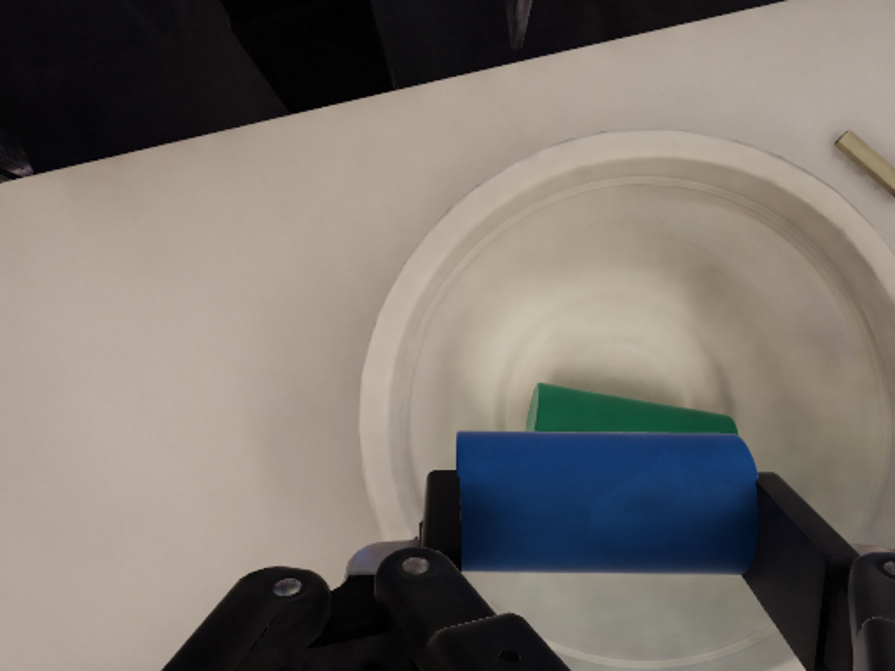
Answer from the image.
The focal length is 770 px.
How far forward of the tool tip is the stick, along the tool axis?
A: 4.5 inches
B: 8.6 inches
A
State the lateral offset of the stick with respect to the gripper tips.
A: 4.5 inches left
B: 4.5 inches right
B
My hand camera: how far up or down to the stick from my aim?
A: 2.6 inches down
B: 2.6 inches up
B
